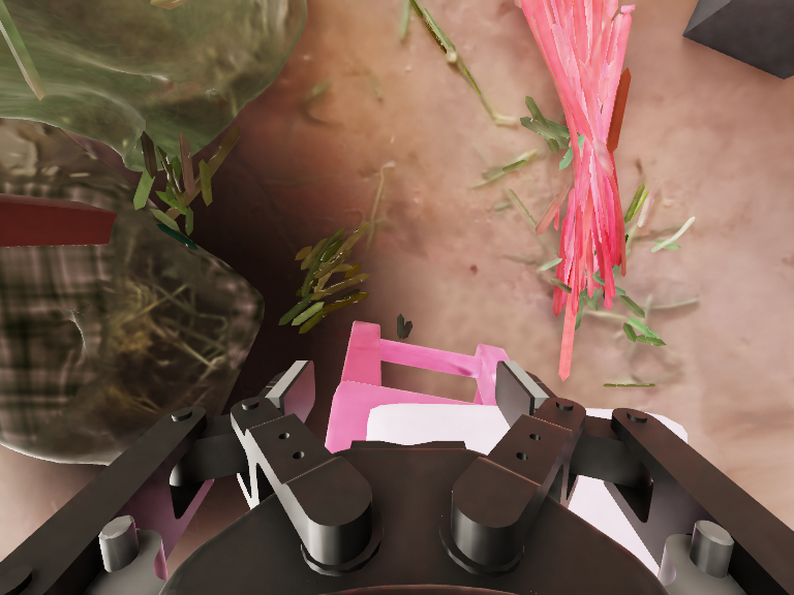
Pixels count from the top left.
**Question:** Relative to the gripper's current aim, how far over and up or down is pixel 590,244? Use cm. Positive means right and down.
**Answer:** [24.6, -6.0]

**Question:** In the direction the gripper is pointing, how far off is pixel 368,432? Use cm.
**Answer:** 6.9

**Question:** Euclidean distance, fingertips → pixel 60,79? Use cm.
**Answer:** 41.9

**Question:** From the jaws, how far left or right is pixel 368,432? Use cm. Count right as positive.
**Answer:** -2.6

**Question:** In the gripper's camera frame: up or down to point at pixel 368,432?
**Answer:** down

